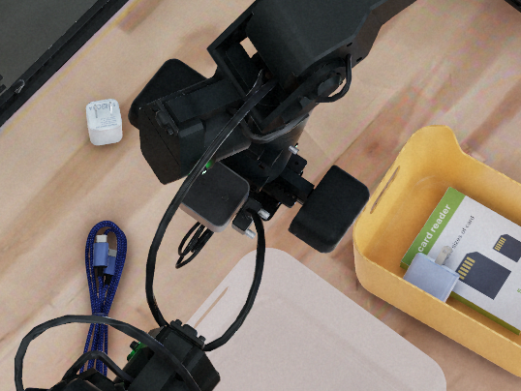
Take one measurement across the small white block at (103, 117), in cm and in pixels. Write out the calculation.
Real size ≈ 4.0 cm
Edge pixels: (100, 99), (108, 144)
Apparent size = √((108 - 100)² + (144 - 99)²) = 46 px
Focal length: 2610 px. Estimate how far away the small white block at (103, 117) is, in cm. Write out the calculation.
Distance = focal length · real size / apparent size = 2610 · 4.0 / 46 = 227.0 cm
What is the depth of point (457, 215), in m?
2.157
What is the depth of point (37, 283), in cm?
214.6
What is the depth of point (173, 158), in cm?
182.7
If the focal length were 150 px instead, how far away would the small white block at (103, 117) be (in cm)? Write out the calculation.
Distance = focal length · real size / apparent size = 150 · 4.0 / 46 = 13.0 cm
